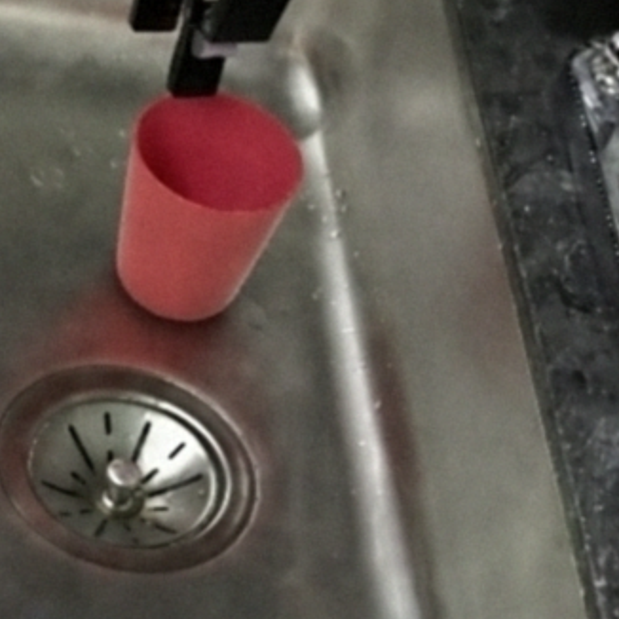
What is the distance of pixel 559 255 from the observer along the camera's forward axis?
1.091m

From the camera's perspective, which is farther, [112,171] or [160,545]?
[112,171]

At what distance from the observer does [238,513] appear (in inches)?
45.32

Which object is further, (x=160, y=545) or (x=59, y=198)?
(x=59, y=198)

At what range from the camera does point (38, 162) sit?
49.68 inches

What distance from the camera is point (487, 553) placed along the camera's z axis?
42.35 inches

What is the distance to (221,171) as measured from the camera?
4.023ft

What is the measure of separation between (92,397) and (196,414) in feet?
0.154

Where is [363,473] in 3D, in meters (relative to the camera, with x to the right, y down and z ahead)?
(0.024, 0.072, 1.174)

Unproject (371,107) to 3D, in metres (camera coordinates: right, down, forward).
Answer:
(0.030, -0.098, 1.288)

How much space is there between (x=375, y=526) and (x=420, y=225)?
0.142 metres

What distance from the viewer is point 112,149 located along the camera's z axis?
128.2 centimetres

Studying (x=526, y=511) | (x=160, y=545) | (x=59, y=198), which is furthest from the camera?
(x=59, y=198)

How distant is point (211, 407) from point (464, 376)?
0.127m

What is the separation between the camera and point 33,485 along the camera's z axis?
1133 mm

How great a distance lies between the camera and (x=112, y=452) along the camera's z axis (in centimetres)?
117.8

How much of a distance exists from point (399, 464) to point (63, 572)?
162mm
